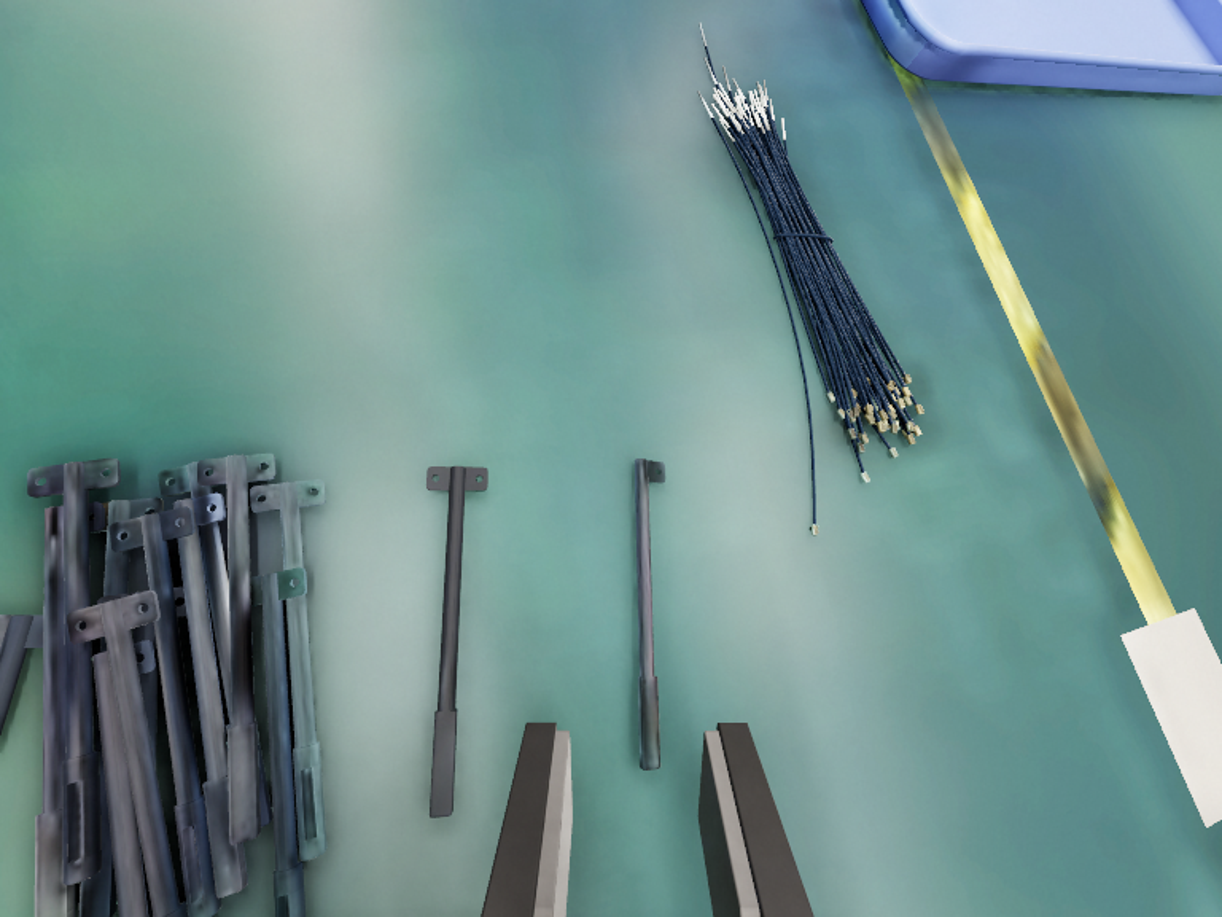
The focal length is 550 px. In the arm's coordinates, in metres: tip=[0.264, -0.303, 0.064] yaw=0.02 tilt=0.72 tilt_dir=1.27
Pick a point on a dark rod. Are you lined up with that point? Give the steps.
Dark rod: pixel (443, 769)
Where the gripper would land if it went straight down: (596, 745)
Gap right in the image ≈ -0.042 m
Gap up in the image ≈ -0.003 m
Image right, in the arm's axes = (cos(yaw), sin(yaw)) = (cos(0.02), sin(0.02)) = (1.000, 0.020)
Image up, in the arm's axes = (-sin(yaw), cos(yaw)) = (-0.020, 1.000)
Move = gap right · image right + gap up · image up = -0.042 · (1.000, 0.020) + (-0.003) · (-0.020, 1.000) = (-0.042, -0.004) m
Target = tip + move = (0.264, -0.303) + (-0.042, -0.004) = (0.222, -0.307) m
Distance to move = √((-0.042)² + (-0.004)²) = 0.042 m
Lined up (within 0.02 m)? 0.042 ≥ 0.02, so no
